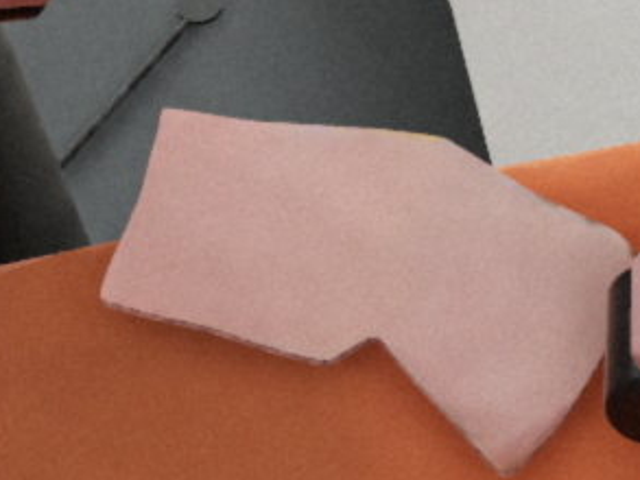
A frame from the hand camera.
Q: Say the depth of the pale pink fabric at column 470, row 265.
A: The camera is 21.6 cm from the pale pink fabric at column 470, row 265.
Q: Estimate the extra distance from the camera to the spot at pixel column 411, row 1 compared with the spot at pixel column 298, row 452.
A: Around 55.8 cm, I think.
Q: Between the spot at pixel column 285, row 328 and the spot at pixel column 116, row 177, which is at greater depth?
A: The spot at pixel column 116, row 177 lies farther out.
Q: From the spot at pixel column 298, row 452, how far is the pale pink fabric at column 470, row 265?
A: Just about 4.2 cm.
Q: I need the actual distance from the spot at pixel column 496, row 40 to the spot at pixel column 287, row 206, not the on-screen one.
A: Just about 107.0 cm.
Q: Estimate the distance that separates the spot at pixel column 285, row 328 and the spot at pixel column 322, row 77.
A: About 53.5 cm, straight-line.
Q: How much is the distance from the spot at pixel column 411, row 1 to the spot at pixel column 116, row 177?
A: Estimated: 20.3 cm.
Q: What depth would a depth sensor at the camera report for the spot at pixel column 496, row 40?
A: That's 126.2 cm.
